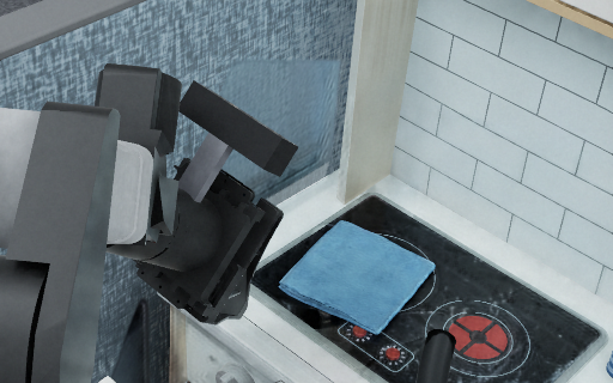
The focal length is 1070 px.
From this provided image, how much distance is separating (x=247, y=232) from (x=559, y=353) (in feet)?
1.039

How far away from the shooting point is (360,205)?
1.057 m

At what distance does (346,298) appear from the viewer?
3.079 ft

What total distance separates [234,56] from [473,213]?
0.913 ft

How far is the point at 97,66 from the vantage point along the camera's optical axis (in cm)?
89.2

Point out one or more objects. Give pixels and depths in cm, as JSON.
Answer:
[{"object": "blue napkin", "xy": [335, 280], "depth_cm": 95.8}]

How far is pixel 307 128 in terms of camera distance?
118.2cm

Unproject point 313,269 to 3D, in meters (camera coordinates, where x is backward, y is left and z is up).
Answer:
(-0.967, -0.006, -0.071)

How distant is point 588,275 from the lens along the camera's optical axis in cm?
98.2

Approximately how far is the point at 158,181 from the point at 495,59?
423 mm

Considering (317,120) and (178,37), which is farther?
(317,120)

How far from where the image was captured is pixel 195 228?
742 mm

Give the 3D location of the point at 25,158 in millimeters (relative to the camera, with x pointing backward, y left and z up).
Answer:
(-429, 113, 13)

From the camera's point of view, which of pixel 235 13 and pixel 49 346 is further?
pixel 235 13

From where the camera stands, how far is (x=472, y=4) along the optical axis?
3.082 feet

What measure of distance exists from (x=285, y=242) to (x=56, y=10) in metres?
0.307

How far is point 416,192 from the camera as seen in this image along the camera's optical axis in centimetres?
108.7
